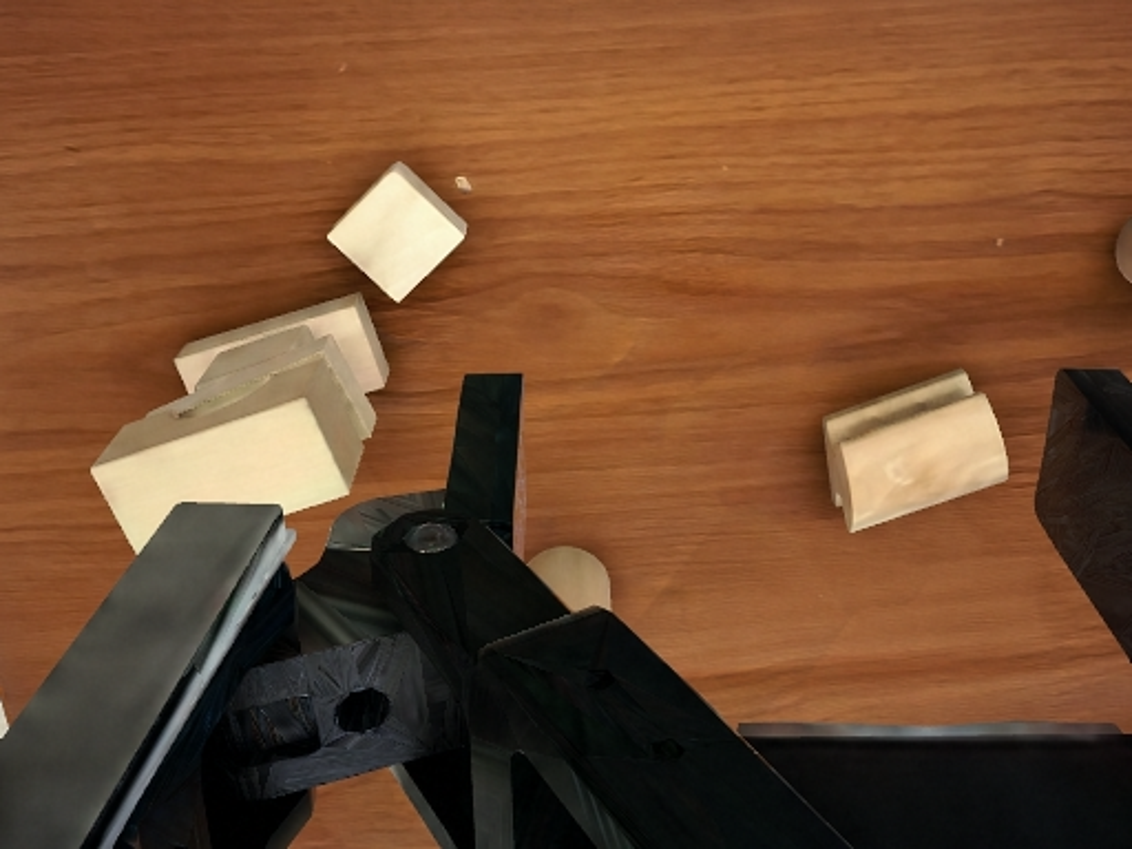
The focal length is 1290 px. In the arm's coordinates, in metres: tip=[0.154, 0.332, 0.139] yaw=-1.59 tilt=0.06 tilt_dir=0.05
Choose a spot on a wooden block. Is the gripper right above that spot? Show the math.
Wooden block: at (876, 456)
Going straight down, the gripper lands at: (657, 112)
Error right in the image ~ 0.069 m
Error up in the image ~ -0.100 m
Image right, in the arm's axes = (cos(yaw), sin(yaw)) = (cos(-1.59), sin(-1.59)) = (-0.019, -1.000)
Image up, in the arm's axes = (-sin(yaw), cos(yaw)) = (1.000, -0.019)
Move = error right * image right + error up * image up = 0.069 * (-0.019, -1.000) + (-0.100) * (1.000, -0.019) = (-0.101, -0.067) m
New position = tip + move = (0.154, 0.332) + (-0.101, -0.067) = (0.053, 0.265) m
Distance to move = sqrt((-0.101)**2 + (-0.067)**2) = 0.121 m
Lined up (within 0.02 m)? 0.121 >= 0.02, so no
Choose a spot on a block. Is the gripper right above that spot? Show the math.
Block: at (233, 365)
Going straight down, the gripper lands at: (657, 112)
Error right in the image ~ -0.125 m
Error up in the image ~ -0.066 m
Image right, in the arm's axes = (cos(yaw), sin(yaw)) = (cos(-1.59), sin(-1.59)) = (-0.019, -1.000)
Image up, in the arm's axes = (-sin(yaw), cos(yaw)) = (1.000, -0.019)
Move = error right * image right + error up * image up = -0.125 * (-0.019, -1.000) + (-0.066) * (1.000, -0.019) = (-0.064, 0.126) m
New position = tip + move = (0.154, 0.332) + (-0.064, 0.126) = (0.090, 0.458) m
Distance to move = sqrt((-0.064)**2 + 0.126**2) = 0.141 m
Lined up (within 0.02 m)? 0.141 >= 0.02, so no
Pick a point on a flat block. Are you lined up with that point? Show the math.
Flat block: at (363, 412)
Going straight down, the gripper lands at: (657, 112)
Error right in the image ~ -0.085 m
Error up in the image ~ -0.075 m
Image right, in the arm's axes = (cos(yaw), sin(yaw)) = (cos(-1.59), sin(-1.59)) = (-0.019, -1.000)
Image up, in the arm's axes = (-sin(yaw), cos(yaw)) = (1.000, -0.019)
Move = error right * image right + error up * image up = -0.085 * (-0.019, -1.000) + (-0.075) * (1.000, -0.019) = (-0.073, 0.086) m
New position = tip + move = (0.154, 0.332) + (-0.073, 0.086) = (0.081, 0.418) m
Distance to move = sqrt((-0.073)**2 + 0.086**2) = 0.113 m
Lined up (within 0.02 m)? 0.113 >= 0.02, so no
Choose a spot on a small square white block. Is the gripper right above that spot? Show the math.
Small square white block: at (399, 228)
Going straight down, the gripper lands at: (657, 112)
Error right in the image ~ -0.077 m
Error up in the image ~ -0.031 m
Image right, in the arm's axes = (cos(yaw), sin(yaw)) = (cos(-1.59), sin(-1.59)) = (-0.019, -1.000)
Image up, in the arm's axes = (-sin(yaw), cos(yaw)) = (1.000, -0.019)
Move = error right * image right + error up * image up = -0.077 * (-0.019, -1.000) + (-0.031) * (1.000, -0.019) = (-0.030, 0.078) m
New position = tip + move = (0.154, 0.332) + (-0.030, 0.078) = (0.124, 0.410) m
Distance to move = sqrt((-0.030)**2 + 0.078**2) = 0.084 m
Lined up (within 0.02 m)? 0.084 >= 0.02, so no
